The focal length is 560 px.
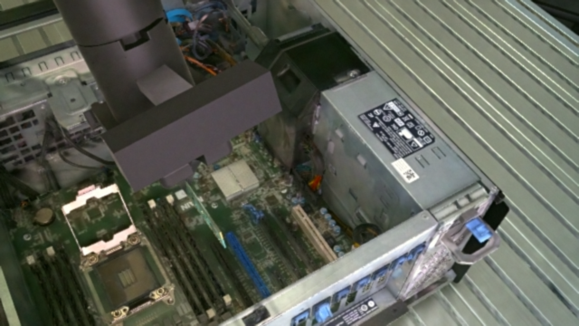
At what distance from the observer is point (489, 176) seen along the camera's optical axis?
0.72 m

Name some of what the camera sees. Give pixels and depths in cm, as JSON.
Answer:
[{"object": "green ram stick", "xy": [191, 197], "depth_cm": 44.9}]

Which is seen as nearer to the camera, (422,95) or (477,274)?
(477,274)

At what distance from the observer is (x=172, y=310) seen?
0.57 metres

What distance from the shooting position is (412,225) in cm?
46.6

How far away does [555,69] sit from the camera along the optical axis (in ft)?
2.80

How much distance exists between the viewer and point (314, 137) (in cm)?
61.7

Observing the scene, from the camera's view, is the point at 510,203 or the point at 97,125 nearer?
the point at 97,125

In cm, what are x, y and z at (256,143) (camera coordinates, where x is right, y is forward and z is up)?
(-4.2, 70.2, 2.5)

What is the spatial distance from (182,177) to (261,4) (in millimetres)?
438

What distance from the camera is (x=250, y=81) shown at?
28.8 cm

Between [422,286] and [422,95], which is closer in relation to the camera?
[422,286]

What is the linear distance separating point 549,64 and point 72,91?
27.17 inches

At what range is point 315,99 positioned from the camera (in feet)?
1.86

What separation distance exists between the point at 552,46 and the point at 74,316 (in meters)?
0.79

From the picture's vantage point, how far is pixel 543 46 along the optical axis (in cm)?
88.3

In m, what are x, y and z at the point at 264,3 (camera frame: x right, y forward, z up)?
(-0.033, 0.728, 0.209)

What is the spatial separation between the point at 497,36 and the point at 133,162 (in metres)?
0.77
